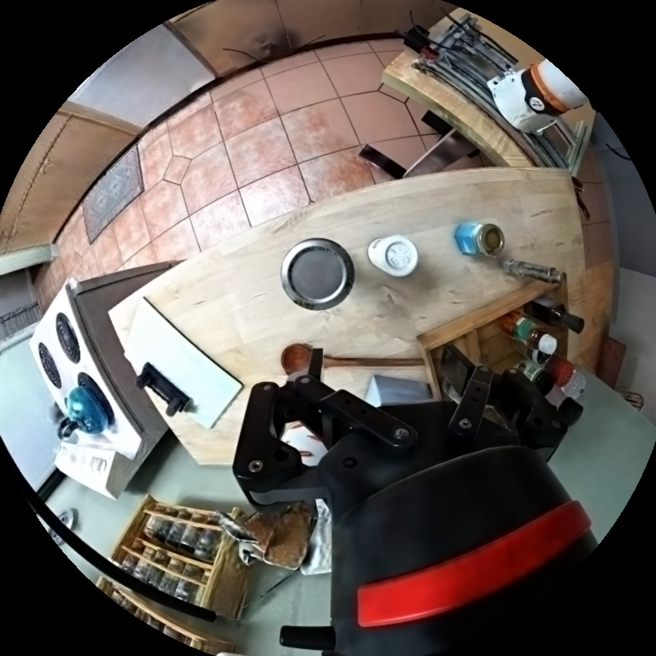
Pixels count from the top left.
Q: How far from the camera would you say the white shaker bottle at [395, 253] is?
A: 26.8 cm.
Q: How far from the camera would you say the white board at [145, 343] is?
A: 44.4 cm.
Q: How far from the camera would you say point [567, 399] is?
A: 29.2 cm.
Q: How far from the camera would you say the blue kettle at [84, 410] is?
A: 46.1 cm.
